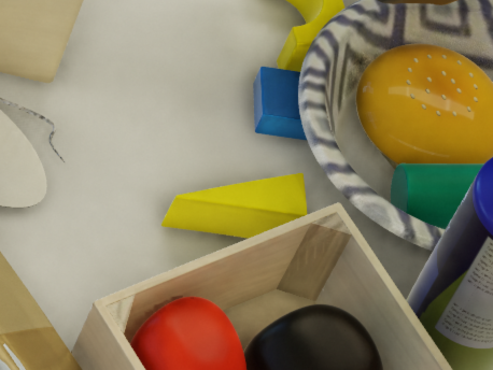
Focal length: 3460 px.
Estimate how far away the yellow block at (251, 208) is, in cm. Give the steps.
True span ≈ 6.6 cm
Opposite edges: (161, 224), (305, 200)
Span in the image = √((305 − 161)² + (224 − 200)²) = 146 px
Distance from the camera = focal length × true span / span in the image = 3460 × 6.6 / 146 = 156.4 cm
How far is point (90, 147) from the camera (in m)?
1.599
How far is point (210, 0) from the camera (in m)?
1.663
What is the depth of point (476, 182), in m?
1.461
